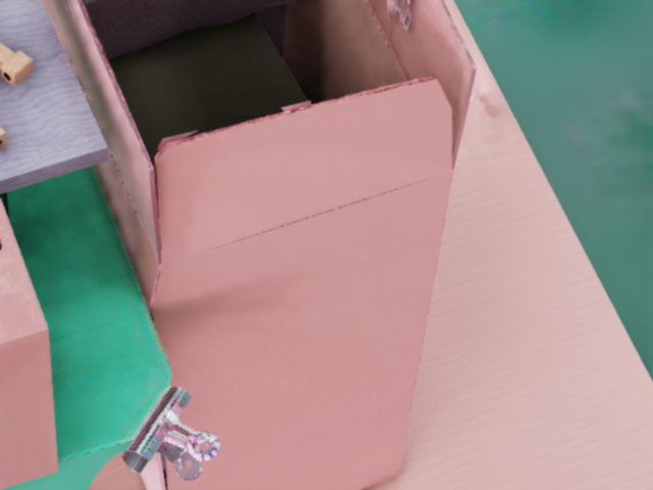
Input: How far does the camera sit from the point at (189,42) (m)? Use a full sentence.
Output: The point at (189,42) sits 2.48 m from the camera.
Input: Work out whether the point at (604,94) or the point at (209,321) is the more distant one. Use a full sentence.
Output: Between the point at (604,94) and the point at (209,321), the object deeper in the scene is the point at (604,94).
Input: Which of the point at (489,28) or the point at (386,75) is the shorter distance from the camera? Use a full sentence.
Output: Of the two, the point at (489,28) and the point at (386,75), the one nearest the camera is the point at (386,75).
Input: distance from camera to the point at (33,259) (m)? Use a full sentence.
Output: The point at (33,259) appears at a camera distance of 2.27 m.
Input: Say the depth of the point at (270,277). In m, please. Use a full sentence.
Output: From the lens, the point at (270,277) is about 2.30 m away.
